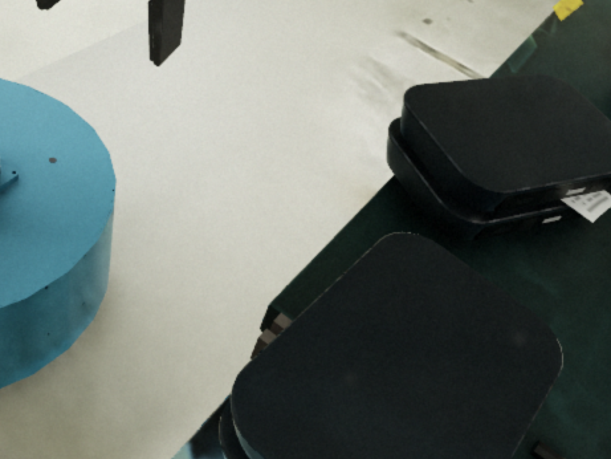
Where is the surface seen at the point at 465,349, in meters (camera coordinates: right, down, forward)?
(0.077, 0.058, 0.319)

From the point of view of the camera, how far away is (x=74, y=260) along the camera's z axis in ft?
3.089

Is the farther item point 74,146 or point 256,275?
point 256,275

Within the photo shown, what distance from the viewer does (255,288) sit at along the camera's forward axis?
4.437 ft

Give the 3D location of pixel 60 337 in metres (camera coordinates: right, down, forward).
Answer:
(-0.411, 0.181, 1.034)

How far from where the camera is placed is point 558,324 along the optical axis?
431 millimetres

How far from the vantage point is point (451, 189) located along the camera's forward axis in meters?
0.430

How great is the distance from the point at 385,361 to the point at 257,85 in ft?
5.300

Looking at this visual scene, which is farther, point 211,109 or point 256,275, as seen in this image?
point 211,109

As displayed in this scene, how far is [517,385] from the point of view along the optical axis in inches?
12.34

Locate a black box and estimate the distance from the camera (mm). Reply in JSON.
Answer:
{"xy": [504, 165], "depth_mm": 430}

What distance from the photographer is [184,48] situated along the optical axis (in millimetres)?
1863

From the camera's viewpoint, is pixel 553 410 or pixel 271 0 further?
pixel 271 0

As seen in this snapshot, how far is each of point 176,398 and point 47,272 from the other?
364mm

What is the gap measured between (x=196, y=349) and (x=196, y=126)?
0.663 m

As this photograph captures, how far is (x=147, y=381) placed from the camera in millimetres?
1145

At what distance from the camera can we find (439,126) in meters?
0.440

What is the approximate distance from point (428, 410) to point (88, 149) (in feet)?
3.118
